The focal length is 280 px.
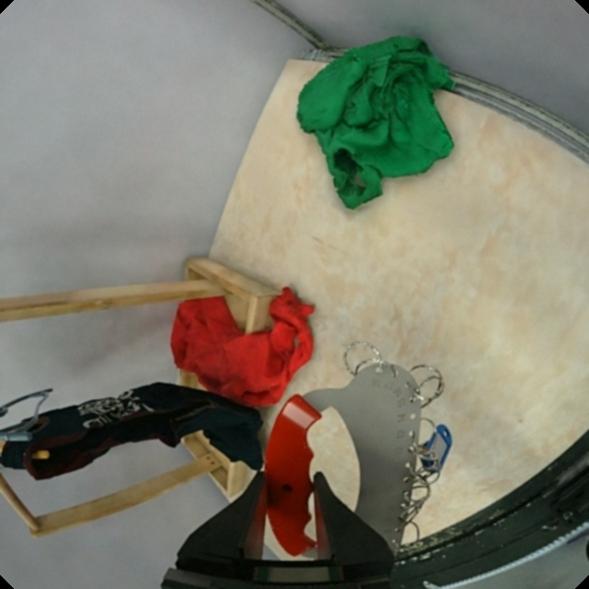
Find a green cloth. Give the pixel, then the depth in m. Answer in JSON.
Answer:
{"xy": [366, 107], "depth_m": 0.271}

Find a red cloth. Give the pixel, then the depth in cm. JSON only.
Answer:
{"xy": [257, 357], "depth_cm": 44.0}

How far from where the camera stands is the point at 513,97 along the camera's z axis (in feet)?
0.742

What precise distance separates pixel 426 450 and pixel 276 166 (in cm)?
46.1

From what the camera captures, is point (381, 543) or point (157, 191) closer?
point (381, 543)

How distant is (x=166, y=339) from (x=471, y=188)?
733 millimetres

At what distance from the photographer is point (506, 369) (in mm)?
251

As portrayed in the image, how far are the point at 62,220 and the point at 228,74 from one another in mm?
375

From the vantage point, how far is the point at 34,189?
27.5cm

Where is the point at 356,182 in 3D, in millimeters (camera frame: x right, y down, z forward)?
(86, -155, 360)

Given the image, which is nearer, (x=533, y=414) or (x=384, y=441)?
(x=384, y=441)

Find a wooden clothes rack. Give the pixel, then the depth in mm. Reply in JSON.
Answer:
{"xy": [234, 284], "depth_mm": 468}

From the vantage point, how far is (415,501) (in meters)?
0.121

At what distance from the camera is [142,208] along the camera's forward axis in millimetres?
439

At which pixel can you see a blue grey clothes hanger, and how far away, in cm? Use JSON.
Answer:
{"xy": [27, 436], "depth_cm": 15.4}

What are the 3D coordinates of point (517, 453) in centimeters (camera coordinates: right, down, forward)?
(28.2, 20.0, 23.3)

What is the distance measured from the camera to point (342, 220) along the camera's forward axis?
382 mm

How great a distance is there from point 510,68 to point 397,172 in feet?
0.753

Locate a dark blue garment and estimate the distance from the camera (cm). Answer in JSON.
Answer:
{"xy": [147, 411], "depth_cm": 33.7}

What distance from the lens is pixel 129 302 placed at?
1.184 ft

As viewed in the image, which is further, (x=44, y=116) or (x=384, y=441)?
(x=44, y=116)

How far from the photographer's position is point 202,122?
40.9 centimetres
